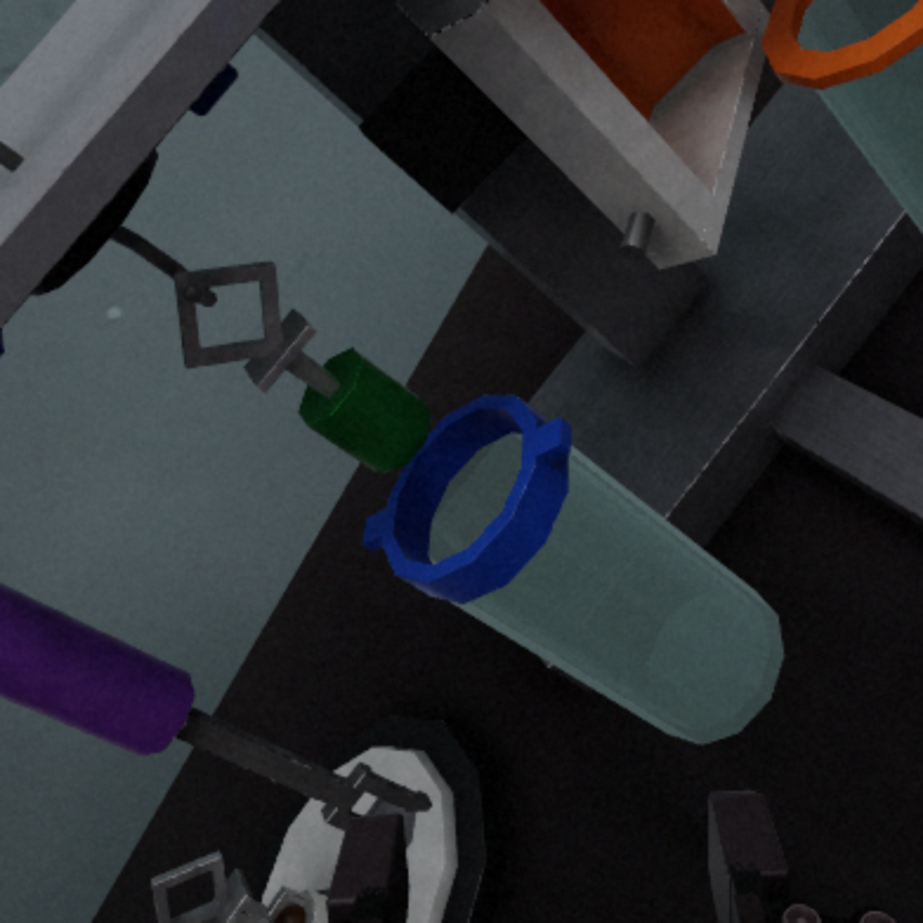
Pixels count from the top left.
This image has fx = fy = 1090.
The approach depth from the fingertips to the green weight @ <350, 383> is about 6.4 cm.
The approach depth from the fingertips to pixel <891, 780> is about 7.1 cm.
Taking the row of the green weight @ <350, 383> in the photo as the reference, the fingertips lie below it.
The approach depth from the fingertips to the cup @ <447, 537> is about 10.2 cm.
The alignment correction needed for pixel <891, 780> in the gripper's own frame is 8.1 cm to the right and 4.8 cm down.
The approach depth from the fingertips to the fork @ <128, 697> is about 3.3 cm.
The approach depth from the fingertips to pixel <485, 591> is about 6.9 cm.
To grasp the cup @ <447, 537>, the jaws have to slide left.
